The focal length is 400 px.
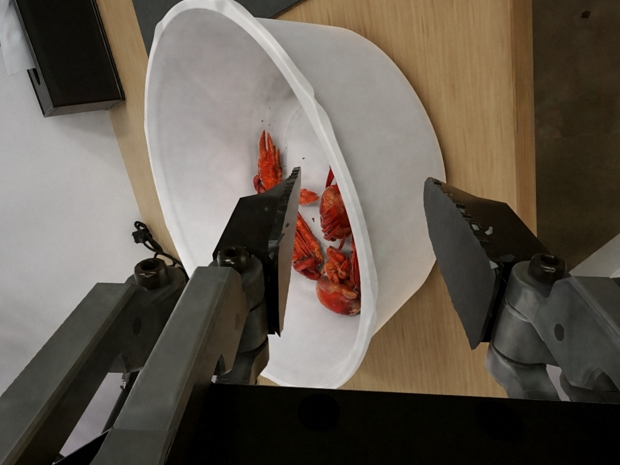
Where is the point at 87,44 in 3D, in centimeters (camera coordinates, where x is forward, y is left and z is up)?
(55.6, 30.8, 26.1)

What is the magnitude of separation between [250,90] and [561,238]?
84.8 cm

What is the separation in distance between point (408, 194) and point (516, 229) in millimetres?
104

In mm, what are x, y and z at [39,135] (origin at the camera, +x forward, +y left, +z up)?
(637, 429, 154)

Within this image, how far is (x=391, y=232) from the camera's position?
0.583 ft

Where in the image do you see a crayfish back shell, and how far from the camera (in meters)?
[346,303], 0.286 meters

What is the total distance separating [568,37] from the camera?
76.9cm

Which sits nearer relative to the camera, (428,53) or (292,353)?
(428,53)

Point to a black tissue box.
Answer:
(52, 62)

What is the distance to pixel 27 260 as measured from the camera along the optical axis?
643 mm

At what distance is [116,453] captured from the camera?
33 millimetres

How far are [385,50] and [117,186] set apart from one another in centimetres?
62.2

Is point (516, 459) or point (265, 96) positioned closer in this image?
point (516, 459)

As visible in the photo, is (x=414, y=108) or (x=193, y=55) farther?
(x=193, y=55)

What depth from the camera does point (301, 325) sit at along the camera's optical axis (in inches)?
12.13

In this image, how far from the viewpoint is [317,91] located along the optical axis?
169mm

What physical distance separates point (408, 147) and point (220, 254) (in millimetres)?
145

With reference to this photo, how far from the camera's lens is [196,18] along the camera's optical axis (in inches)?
8.25

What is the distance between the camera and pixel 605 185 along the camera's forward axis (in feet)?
2.614
